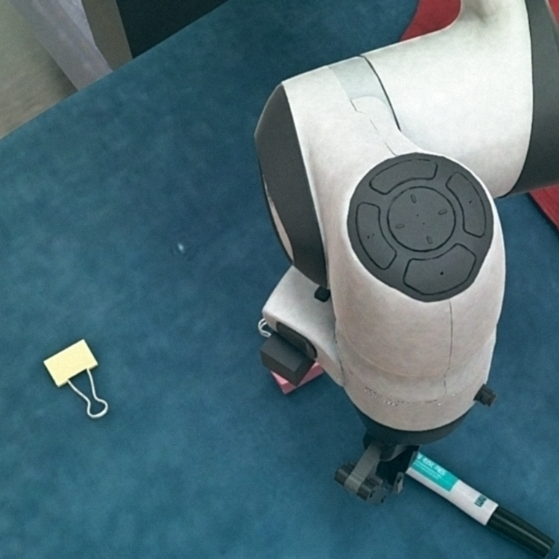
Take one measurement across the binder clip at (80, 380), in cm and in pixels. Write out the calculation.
Real span ~ 5.7 cm
Edges: (63, 350), (101, 416)
Span in pixels = sqrt((101 - 63)**2 + (416 - 350)**2) = 76 px
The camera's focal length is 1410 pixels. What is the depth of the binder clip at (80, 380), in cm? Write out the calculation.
Depth = focal length * real span / span in pixels = 1410 * 5.7 / 76 = 105.8 cm
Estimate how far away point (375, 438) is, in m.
0.85
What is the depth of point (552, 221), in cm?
105.5
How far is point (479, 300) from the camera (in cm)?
66.9
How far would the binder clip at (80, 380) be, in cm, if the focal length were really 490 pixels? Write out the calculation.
Depth = focal length * real span / span in pixels = 490 * 5.7 / 76 = 36.8 cm
